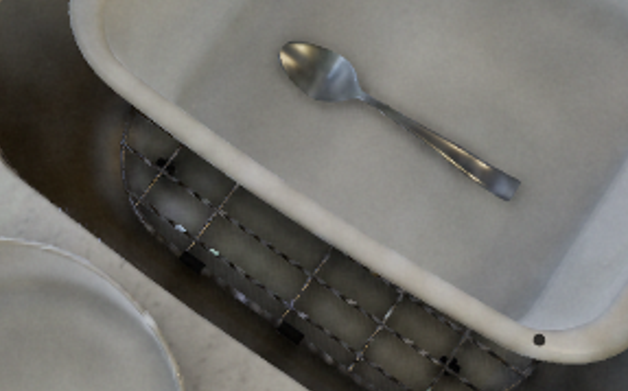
excess range of the point at column 7, row 140 relative to the point at column 40, row 374 (cm): 10
the metal sink grid at column 158, row 167 depth (from camera) (cm): 69
the point at column 84, row 302–the metal sink grid at column 158, row 167 distance (cm): 26
the point at column 31, row 202 distance from viewpoint (cm): 46
dist the point at column 7, row 140 to the point at column 31, row 202 (cm): 9
camera depth of the point at column 386, row 350 (cm): 67
the point at column 82, row 25 depth from viewpoint (cm): 52
